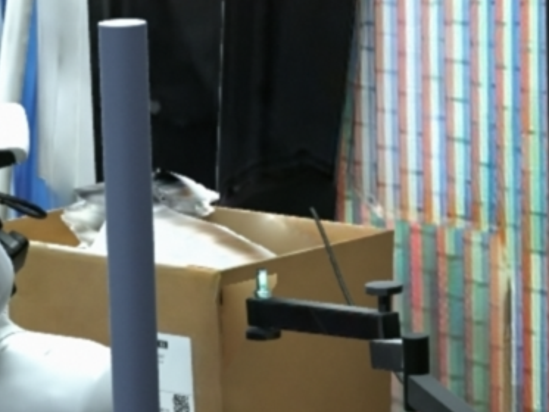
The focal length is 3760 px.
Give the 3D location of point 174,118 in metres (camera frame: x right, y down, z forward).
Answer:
(-0.118, -0.103, 4.415)

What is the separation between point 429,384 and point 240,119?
114.7cm

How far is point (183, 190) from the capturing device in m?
4.056

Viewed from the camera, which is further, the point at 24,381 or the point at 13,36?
the point at 13,36

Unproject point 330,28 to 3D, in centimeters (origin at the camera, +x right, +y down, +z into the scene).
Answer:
(6.3, -20.1, 426.4)

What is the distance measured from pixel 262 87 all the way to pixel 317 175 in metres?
0.119

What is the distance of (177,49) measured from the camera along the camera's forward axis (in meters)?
4.394

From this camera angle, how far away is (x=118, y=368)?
258.8cm

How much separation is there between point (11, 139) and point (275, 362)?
527 millimetres

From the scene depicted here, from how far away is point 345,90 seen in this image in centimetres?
427.7

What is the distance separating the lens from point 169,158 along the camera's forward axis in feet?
14.524

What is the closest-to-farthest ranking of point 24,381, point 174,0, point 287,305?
point 24,381, point 287,305, point 174,0

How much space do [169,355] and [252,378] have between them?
0.293ft

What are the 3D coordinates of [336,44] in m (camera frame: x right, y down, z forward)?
(0.070, -0.183, 4.266)

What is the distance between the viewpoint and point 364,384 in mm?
4019

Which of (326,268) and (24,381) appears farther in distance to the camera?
(326,268)

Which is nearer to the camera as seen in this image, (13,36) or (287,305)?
(287,305)

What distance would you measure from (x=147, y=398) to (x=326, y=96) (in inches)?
67.82

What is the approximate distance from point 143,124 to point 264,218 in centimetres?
158.1

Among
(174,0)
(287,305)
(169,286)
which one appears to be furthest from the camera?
(174,0)

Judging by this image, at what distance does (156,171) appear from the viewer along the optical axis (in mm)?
4089

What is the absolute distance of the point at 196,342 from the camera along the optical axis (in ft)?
12.700

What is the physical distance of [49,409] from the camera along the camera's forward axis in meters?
3.055
